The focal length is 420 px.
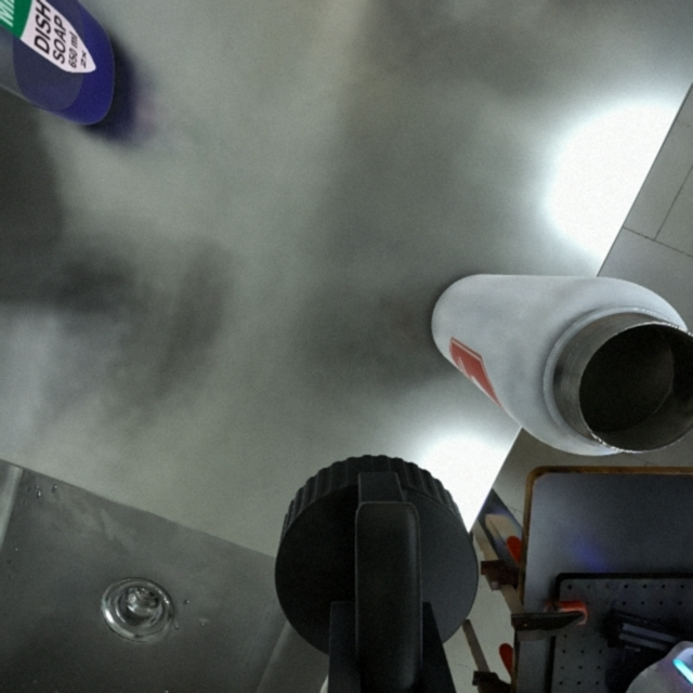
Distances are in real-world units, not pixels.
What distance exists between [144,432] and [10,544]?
547 mm

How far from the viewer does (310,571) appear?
137mm

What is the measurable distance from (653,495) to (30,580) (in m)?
1.012

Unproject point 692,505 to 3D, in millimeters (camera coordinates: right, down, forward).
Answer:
(464, 213, 558)

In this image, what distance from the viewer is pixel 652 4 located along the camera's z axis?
35.1 cm

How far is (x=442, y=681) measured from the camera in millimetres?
91

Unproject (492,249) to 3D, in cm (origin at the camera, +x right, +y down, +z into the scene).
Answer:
(13.6, -9.0, 38.7)

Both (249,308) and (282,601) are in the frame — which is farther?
(249,308)

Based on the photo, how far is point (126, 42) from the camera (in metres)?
0.360

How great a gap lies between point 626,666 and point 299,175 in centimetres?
77.4

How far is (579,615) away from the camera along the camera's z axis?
0.556 meters

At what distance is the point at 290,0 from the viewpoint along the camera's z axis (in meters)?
0.353

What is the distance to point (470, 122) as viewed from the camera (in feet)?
1.208

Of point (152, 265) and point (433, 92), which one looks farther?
point (152, 265)

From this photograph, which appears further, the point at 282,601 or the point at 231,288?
the point at 231,288

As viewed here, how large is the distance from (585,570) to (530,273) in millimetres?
449

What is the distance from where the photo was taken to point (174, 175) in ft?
1.242

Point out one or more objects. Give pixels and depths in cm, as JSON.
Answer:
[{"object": "black lid", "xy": [400, 520], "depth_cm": 9.5}, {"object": "white water bottle", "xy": [585, 387], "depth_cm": 27.1}]
